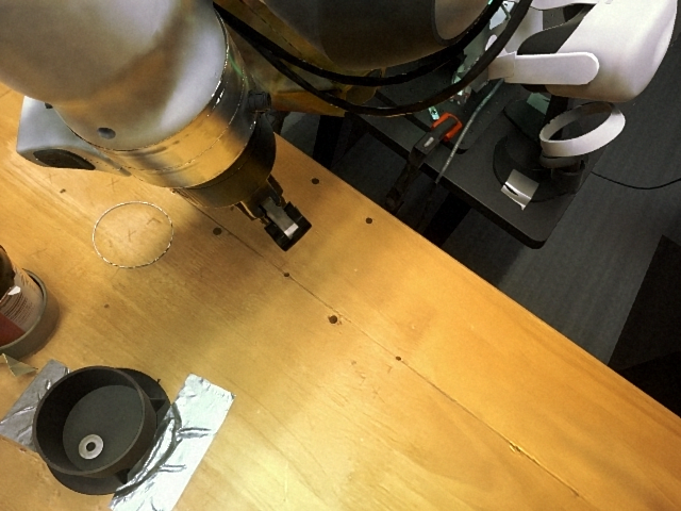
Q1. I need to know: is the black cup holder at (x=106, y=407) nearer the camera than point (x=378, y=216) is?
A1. Yes

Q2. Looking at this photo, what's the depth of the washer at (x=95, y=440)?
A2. Roughly 423 mm.

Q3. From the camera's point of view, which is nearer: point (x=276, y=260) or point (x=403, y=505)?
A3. Looks like point (x=403, y=505).

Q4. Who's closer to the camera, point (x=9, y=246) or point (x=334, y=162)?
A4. I'd say point (x=9, y=246).

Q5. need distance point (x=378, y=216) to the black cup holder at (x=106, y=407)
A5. That's roughly 343 mm.

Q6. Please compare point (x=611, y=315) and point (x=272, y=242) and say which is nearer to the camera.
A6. Point (x=272, y=242), it seems.

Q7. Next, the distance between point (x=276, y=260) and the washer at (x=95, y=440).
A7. Looks like 236 mm.

